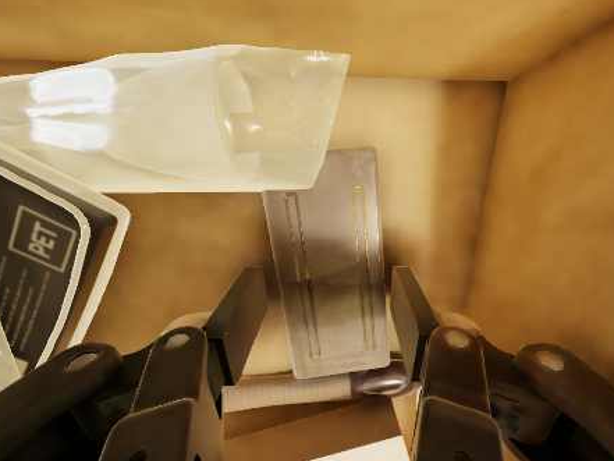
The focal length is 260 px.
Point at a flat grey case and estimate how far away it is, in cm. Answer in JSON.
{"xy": [319, 307], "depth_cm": 10.7}
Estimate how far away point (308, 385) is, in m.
0.121
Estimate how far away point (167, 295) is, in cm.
11.4
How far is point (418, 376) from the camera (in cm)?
7.7
